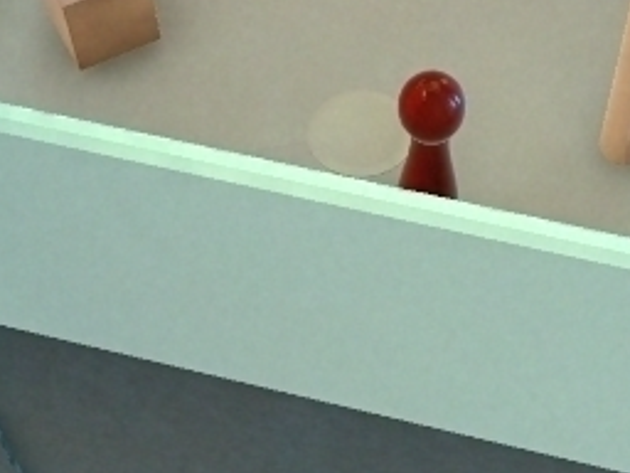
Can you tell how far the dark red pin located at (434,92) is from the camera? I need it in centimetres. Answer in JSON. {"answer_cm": 34.2}
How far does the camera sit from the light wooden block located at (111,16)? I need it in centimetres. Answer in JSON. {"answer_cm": 43.2}
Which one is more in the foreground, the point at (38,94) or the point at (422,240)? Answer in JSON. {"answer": "point at (422,240)"}
